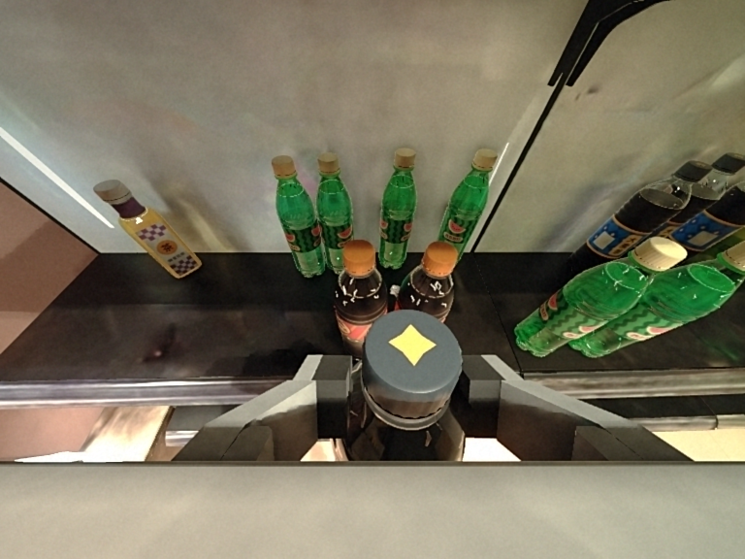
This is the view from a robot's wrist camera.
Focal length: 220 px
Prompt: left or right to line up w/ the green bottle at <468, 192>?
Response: Right.

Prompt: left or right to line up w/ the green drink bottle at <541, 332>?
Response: Right.

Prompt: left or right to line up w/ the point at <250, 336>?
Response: Left.

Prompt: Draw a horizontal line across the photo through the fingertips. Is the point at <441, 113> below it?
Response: No.

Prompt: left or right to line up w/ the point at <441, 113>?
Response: Right.

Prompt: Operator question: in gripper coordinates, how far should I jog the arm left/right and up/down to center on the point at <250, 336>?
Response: Left: 22.6 cm, down: 11.3 cm.

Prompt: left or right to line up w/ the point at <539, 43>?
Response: Right.

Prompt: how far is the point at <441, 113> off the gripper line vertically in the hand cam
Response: Up: 23.1 cm.

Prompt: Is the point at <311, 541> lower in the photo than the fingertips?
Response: Yes.

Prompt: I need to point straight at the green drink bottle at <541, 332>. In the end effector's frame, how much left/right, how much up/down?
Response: Right: 24.7 cm, down: 8.4 cm.

